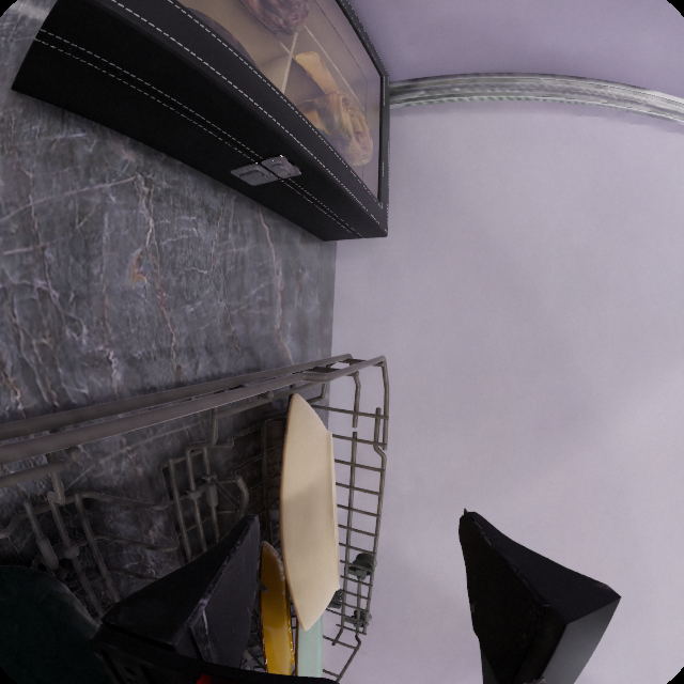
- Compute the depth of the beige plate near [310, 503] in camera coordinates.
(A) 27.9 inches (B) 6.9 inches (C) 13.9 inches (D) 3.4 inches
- (B) 6.9 inches
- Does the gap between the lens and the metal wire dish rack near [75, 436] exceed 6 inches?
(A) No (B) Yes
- (A) No
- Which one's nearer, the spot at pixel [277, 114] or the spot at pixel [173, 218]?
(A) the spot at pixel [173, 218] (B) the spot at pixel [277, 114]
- (B) the spot at pixel [277, 114]
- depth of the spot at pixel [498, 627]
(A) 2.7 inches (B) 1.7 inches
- (A) 2.7 inches
